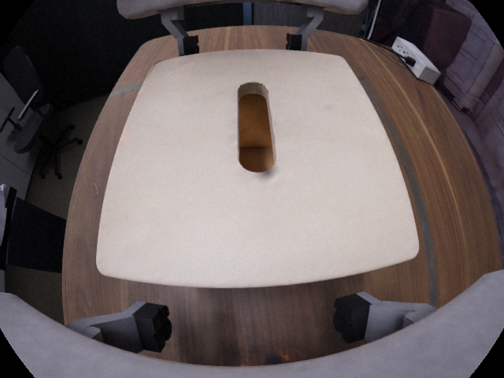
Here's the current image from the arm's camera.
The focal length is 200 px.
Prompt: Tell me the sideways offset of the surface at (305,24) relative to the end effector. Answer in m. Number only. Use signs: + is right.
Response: 0.045

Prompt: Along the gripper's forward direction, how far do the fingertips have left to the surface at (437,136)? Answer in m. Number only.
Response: 0.130

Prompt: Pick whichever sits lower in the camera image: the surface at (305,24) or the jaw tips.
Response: the jaw tips

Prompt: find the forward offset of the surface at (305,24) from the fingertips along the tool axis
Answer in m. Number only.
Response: 0.020

